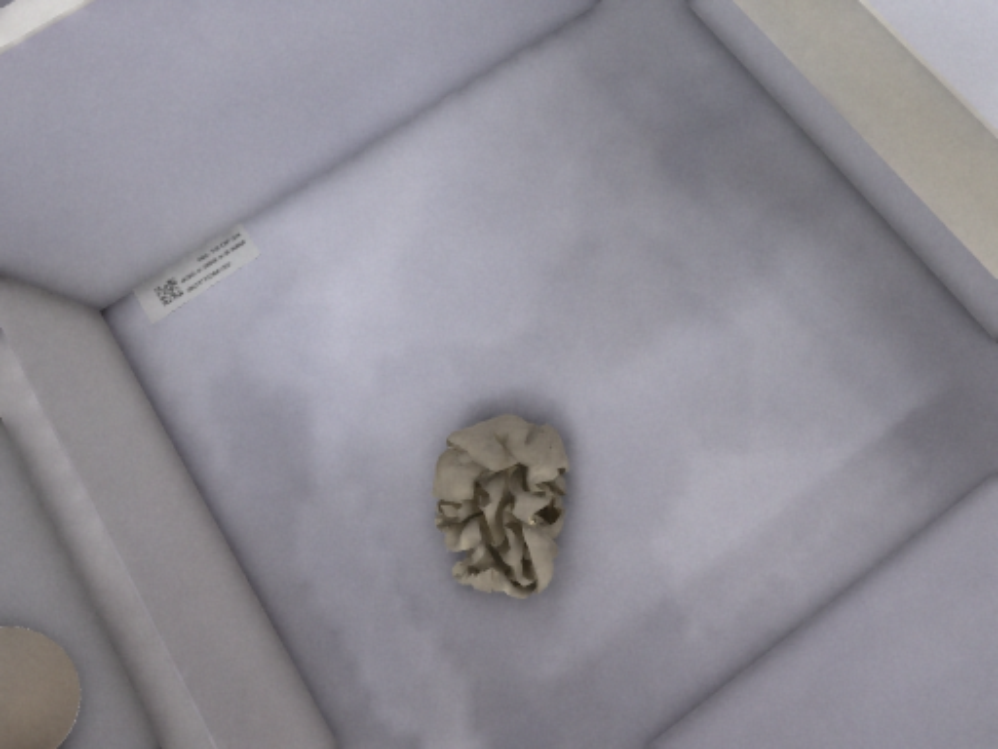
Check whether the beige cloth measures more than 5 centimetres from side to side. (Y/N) Y
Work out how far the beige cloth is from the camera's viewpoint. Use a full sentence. In this image, the depth of the beige cloth is roughly 23.3 centimetres.
